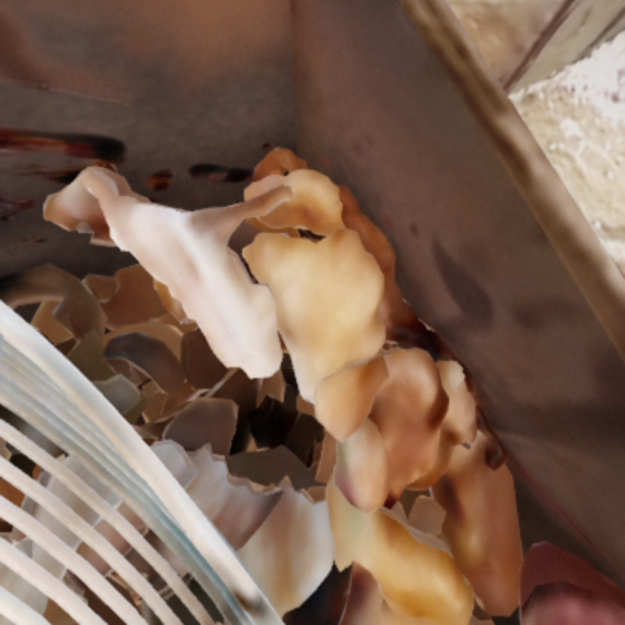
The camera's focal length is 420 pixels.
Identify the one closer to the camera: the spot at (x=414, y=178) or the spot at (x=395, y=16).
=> the spot at (x=395, y=16)
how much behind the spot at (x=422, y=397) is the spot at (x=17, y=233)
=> 1.5 inches
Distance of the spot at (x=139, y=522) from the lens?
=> 4.4 inches
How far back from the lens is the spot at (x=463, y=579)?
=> 4.5 inches
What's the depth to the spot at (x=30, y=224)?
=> 6.2 inches
